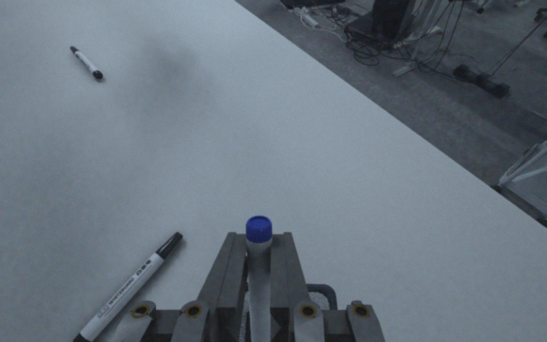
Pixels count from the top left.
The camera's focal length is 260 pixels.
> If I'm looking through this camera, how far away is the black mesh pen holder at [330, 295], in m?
0.197 metres.
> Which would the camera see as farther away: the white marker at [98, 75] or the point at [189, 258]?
The white marker at [98, 75].
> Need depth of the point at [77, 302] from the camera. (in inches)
10.9 inches.
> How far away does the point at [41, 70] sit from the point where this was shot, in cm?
51.4 centimetres.
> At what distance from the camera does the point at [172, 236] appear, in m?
0.321 metres.
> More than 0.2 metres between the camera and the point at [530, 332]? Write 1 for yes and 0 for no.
1
